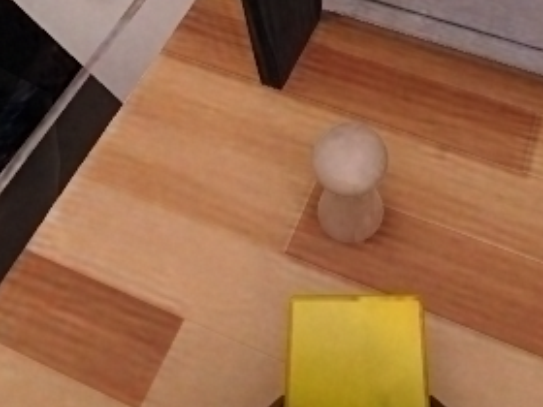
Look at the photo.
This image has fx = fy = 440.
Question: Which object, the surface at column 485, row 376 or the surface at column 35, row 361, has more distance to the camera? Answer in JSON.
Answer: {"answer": "surface at column 35, row 361"}

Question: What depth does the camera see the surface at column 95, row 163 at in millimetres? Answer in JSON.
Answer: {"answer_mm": 187}

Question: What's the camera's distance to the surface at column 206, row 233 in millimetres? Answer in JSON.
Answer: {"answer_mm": 171}

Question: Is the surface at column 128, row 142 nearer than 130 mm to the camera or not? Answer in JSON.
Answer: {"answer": false}

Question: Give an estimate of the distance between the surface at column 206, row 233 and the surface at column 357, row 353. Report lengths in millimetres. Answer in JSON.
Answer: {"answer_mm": 88}

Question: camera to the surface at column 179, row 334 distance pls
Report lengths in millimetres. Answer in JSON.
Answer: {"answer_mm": 163}

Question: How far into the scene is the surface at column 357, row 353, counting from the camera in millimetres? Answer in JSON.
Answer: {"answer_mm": 95}

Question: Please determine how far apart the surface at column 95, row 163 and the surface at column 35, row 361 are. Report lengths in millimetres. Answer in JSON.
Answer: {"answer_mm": 69}

